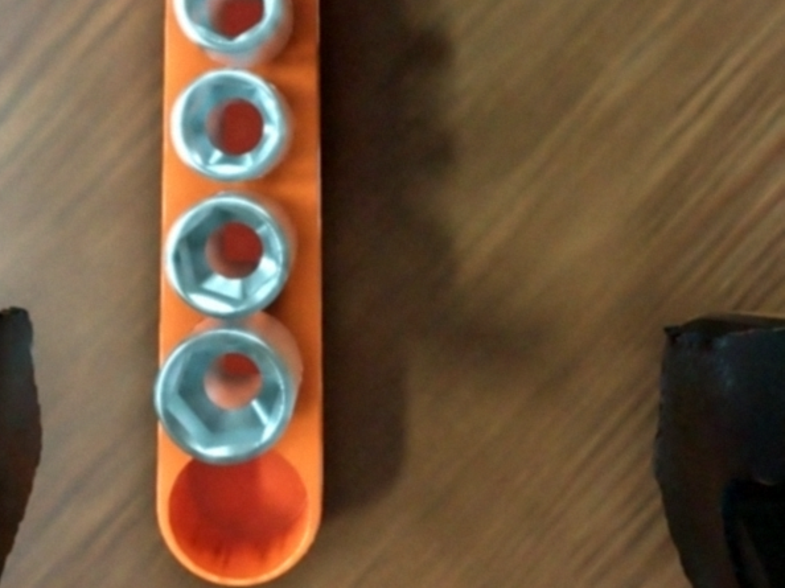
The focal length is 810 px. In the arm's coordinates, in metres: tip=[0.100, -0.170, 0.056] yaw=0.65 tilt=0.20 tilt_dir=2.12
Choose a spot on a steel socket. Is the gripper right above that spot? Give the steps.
Steel socket: at (251, 416)
Spot straight below the gripper: (346, 312)
Offset right in the image ~ -0.010 m
Offset up in the image ~ -0.007 m
Image right, in the arm's axes = (cos(yaw), sin(yaw)) = (cos(0.65), sin(0.65)) = (0.796, 0.605)
Image up, in the arm's axes = (-sin(yaw), cos(yaw)) = (-0.605, 0.796)
Move = offset right * image right + offset up * image up = -0.010 * (0.796, 0.605) + (-0.007) * (-0.605, 0.796) = (-0.004, -0.012) m
Target = tip + move = (0.100, -0.170) + (-0.004, -0.012) = (0.096, -0.182) m
Distance to move = sqrt((-0.004)**2 + (-0.012)**2) = 0.013 m
Lined up (within 0.02 m)? 0.013 < 0.02, so yes
